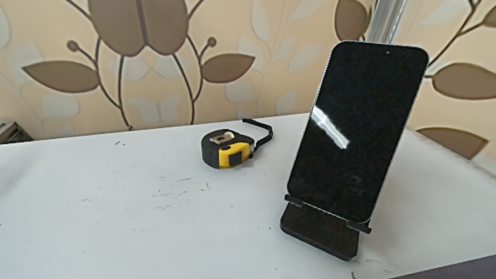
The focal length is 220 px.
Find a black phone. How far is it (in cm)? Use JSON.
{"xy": [376, 97], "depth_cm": 17.5}
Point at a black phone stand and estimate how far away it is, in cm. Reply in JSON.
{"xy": [311, 226], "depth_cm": 21.5}
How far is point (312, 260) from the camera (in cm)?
19.5
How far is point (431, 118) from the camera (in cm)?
39.1
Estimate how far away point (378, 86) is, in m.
0.175
